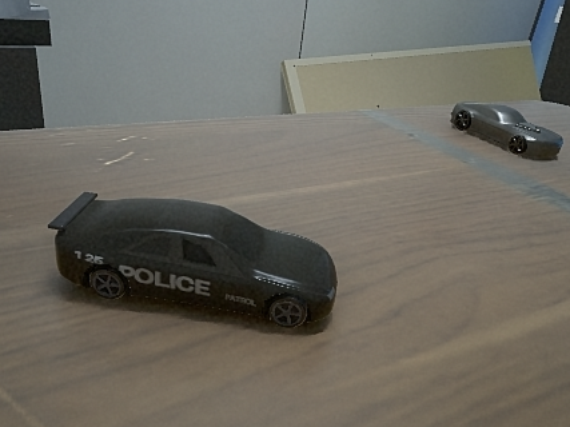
Which one's nearer, the black toy car at <203, 255> or the grey toy car at <521, 134>? Answer in JSON.

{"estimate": "black toy car"}

how much further is the surface at <210, 96> than the surface at <407, 372> from the cam
(in centimetres) Answer in JSON.

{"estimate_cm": 105.1}

Of the surface at <525, 106> and the surface at <206, 106>, which one is farther from the camera? Answer in JSON.

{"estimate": "surface at <206, 106>"}

Can you tell if the surface at <252, 11> is closer to the camera than the surface at <274, 323>? Answer in JSON.

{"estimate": false}

I want to know how far the surface at <310, 332> is from the camera. (in centimetres) Answer in JSON.

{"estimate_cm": 14.3}

How far is it from the surface at <252, 11> over to the surface at <407, 372>? (in centimetres) Answer in JSON.

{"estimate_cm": 113.6}

Say how far the black toy car at <203, 255> is from the grey toy car at <521, 134>. (in centimetres) Answer in JSON.

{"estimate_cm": 24.8}

